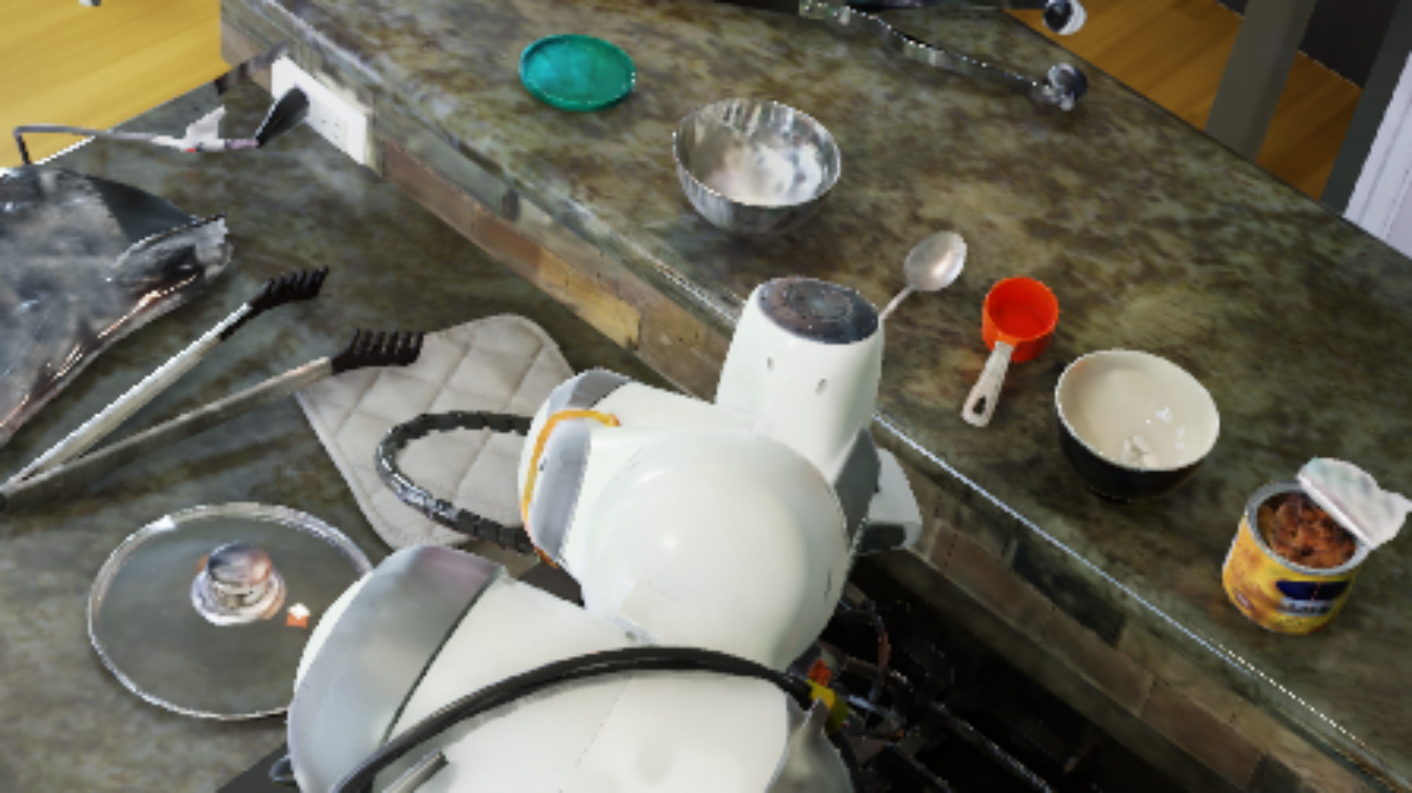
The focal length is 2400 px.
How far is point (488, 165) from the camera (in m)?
1.79
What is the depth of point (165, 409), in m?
1.75
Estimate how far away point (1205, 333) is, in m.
1.78
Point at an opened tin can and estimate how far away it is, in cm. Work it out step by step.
Location: (1274, 598)
Edge pixels: (1250, 618), (1358, 467)
Apparent span = sqrt((1358 - 1250)^2 + (618 - 467)^2) = 186 px
Physical span ≈ 12.7 cm
Depth = focal length * physical span / apparent span = 2400 * 12.7 / 186 = 163.9 cm
